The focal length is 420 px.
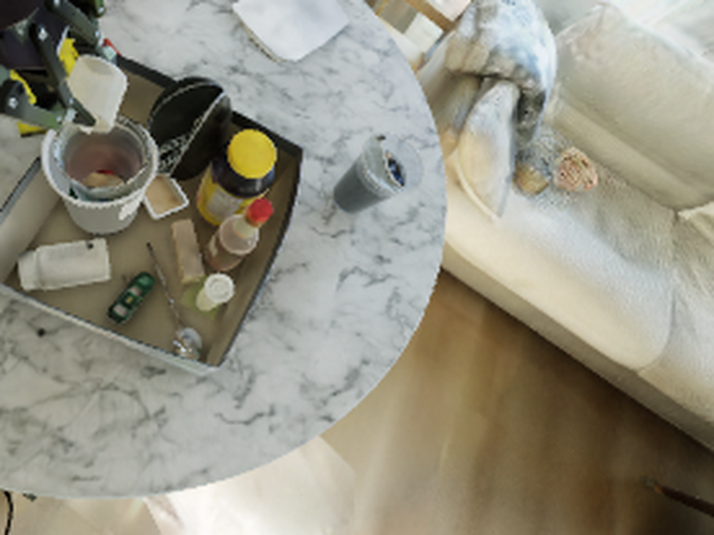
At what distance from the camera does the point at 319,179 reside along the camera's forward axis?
684 mm

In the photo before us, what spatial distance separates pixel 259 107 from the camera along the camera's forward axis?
0.660 meters

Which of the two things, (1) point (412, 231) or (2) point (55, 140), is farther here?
(1) point (412, 231)

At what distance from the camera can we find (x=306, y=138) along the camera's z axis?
2.271ft

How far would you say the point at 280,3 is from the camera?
73.1 cm

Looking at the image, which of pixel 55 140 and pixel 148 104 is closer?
pixel 55 140

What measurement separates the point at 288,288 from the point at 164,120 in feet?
0.962

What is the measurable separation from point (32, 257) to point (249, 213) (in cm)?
25.5

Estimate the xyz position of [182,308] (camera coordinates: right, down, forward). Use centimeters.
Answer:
(-23.0, 5.3, 51.6)

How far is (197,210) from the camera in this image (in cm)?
55.1

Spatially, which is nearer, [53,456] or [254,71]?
[53,456]

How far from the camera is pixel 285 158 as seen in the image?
0.563 meters

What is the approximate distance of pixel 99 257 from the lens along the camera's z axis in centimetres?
42.9

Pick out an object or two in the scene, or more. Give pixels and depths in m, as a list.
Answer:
- black pouch [164, 120]: 0.503 m
- white round container [112, 213]: 0.411 m
- white bottle [76, 262]: 0.415 m
- red capped bottle [234, 236]: 0.466 m

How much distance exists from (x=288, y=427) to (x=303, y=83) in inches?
21.91

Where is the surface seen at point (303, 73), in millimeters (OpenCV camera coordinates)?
(-100, -352, 726)

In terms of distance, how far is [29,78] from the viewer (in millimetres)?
232

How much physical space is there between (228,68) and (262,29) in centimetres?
11.2
